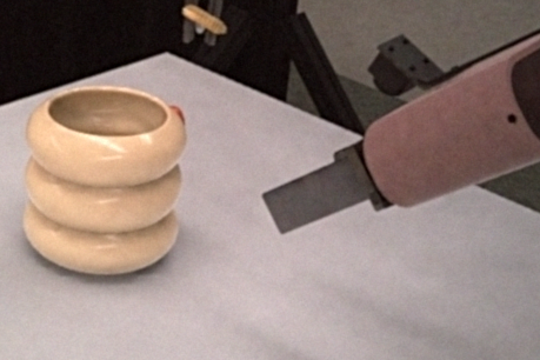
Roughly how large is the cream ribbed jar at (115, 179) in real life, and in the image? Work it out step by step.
Real size ≈ 10.3 cm
Opposite edges: (24, 177), (182, 182)
Size in the image = √((182 - 24)² + (182 - 177)²) = 158 px
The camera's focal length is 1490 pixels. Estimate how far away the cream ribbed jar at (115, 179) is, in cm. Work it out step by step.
Depth = focal length × real size / size in the image = 1490 × 10.3 / 158 = 97.1 cm
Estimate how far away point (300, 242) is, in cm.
104.1
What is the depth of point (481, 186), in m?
2.607
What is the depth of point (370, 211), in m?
1.093
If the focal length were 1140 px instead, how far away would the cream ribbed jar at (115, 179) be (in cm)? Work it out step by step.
Depth = focal length × real size / size in the image = 1140 × 10.3 / 158 = 74.3 cm
